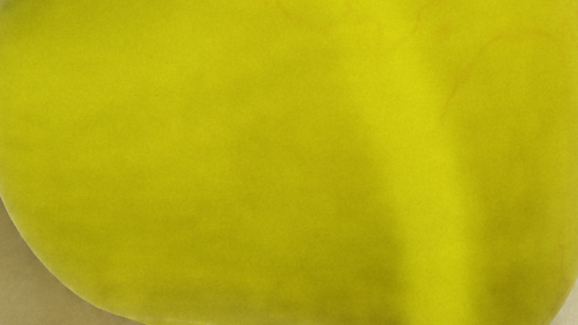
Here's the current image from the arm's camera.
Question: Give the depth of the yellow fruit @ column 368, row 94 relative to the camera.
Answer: It's roughly 10.6 cm from the lens.

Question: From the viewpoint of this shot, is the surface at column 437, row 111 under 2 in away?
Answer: no

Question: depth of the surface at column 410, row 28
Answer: Roughly 10.7 cm.

